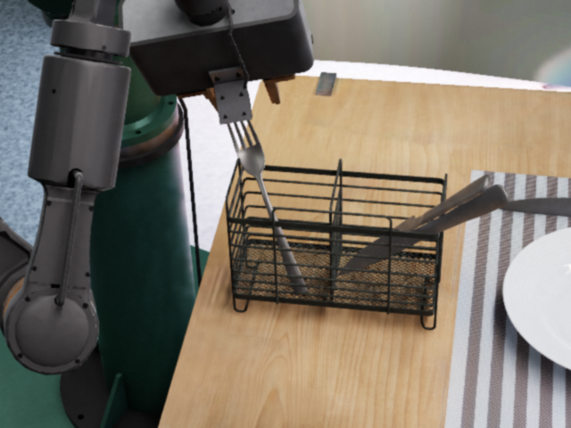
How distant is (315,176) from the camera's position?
55.46 inches

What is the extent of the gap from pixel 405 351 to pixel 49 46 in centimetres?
175.7

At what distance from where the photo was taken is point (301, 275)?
119.5 centimetres

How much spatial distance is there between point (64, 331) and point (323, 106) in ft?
2.247

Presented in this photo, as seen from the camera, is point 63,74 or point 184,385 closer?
point 63,74

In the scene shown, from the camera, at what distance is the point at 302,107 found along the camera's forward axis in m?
1.510

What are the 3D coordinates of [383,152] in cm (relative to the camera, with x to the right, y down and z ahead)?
(11.0, -6.9, 143.8)

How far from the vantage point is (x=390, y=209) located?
1.362 metres

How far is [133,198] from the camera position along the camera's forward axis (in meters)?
1.399

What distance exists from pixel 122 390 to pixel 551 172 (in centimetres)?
60.4

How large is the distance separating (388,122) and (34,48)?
4.816ft

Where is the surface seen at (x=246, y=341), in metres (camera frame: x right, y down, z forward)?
(-0.037, 0.122, 1.220)

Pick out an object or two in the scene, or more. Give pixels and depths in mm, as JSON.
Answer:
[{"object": "black wire cutlery basket", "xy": [334, 226], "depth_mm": 1146}, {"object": "silver knife", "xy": [562, 210], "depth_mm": 1339}, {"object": "silver fork", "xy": [247, 156], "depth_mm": 1216}]

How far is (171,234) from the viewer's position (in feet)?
4.800

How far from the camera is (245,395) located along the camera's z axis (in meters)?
1.168

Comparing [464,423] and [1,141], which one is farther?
[1,141]

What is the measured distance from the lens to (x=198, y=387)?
1.177 metres

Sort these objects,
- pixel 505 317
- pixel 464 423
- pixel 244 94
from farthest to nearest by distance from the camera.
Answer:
pixel 505 317 → pixel 464 423 → pixel 244 94
